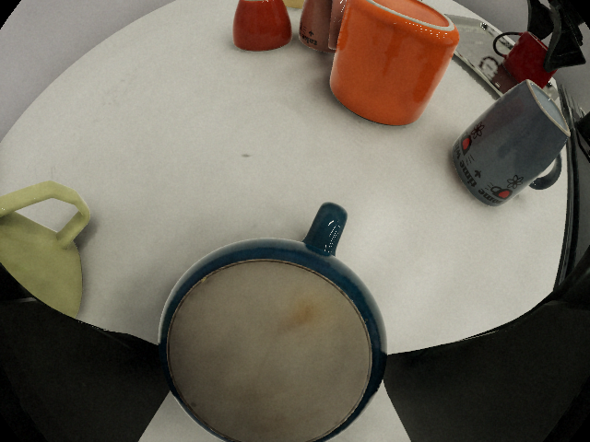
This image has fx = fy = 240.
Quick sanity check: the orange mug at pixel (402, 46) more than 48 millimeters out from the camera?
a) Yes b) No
a
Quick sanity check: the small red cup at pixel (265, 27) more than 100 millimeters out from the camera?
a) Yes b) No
a
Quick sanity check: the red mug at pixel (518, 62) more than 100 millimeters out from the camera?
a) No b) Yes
b
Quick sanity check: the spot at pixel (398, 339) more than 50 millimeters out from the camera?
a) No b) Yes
b
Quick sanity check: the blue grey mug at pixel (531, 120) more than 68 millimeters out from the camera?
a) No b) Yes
b
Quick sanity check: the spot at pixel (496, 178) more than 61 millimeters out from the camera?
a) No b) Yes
b
